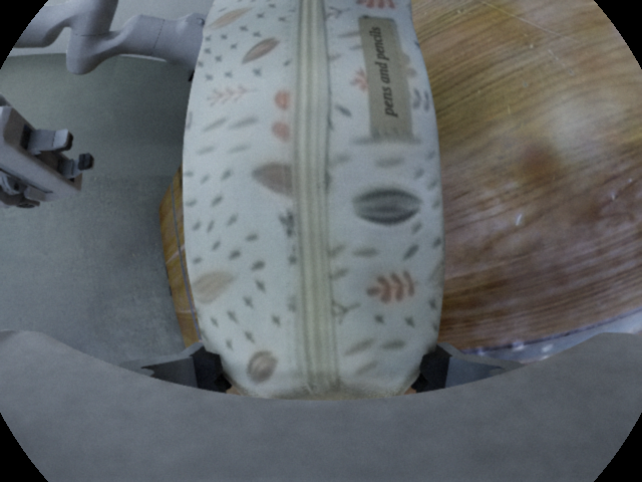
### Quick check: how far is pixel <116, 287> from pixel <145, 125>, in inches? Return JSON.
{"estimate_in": 26.6}

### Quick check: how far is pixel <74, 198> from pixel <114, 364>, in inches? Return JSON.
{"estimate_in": 22.8}

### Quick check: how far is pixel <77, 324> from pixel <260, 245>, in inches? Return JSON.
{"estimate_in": 35.6}

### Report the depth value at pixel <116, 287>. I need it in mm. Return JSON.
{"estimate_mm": 632}

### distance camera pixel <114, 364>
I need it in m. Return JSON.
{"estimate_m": 0.550}

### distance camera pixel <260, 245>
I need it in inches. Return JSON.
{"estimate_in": 2.9}

